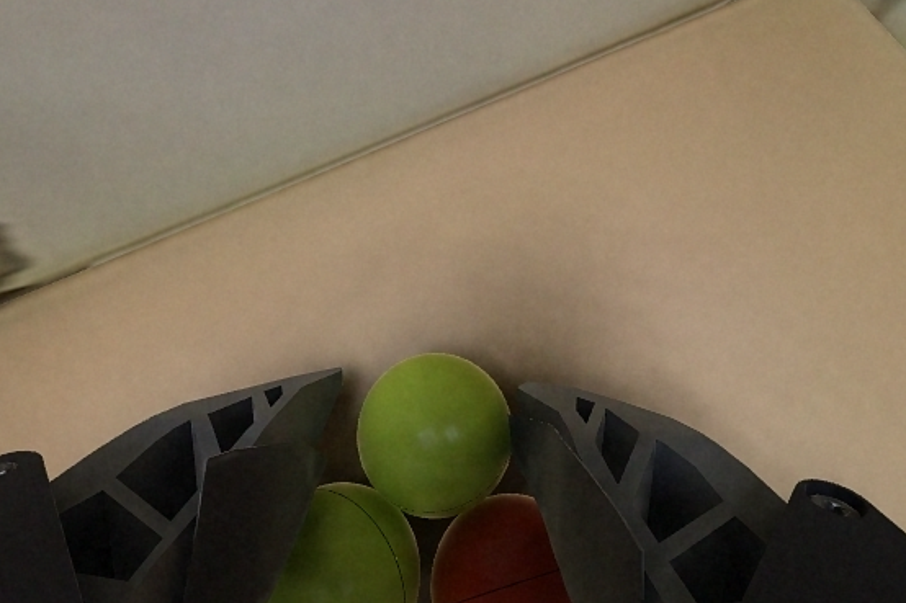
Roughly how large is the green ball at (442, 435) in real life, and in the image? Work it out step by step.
Actual size ≈ 3.2 cm
Endpoints: (356, 435), (509, 435)
Apparent size = 509 - 356 = 153 px
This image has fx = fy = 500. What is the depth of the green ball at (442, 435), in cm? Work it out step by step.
Depth = focal length × actual size / apparent size = 500 × 3.2 / 153 = 10.5 cm
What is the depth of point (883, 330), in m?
0.138
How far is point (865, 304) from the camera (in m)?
0.140
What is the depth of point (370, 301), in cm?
13.9
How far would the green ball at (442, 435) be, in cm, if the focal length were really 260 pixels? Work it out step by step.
Depth = focal length × actual size / apparent size = 260 × 3.2 / 153 = 5.4 cm
